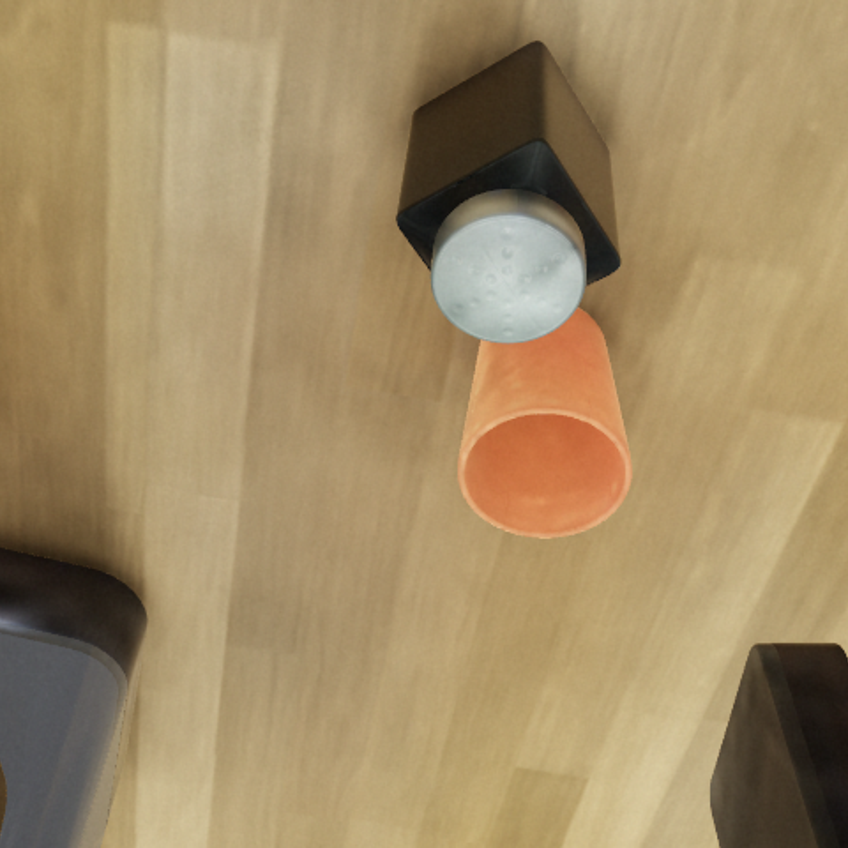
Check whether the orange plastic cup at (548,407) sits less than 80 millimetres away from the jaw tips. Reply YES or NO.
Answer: NO.
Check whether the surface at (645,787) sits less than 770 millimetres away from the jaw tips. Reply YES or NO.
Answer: YES.
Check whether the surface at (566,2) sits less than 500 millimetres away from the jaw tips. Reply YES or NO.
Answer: YES.
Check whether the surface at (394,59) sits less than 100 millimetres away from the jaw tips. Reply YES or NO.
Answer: NO.
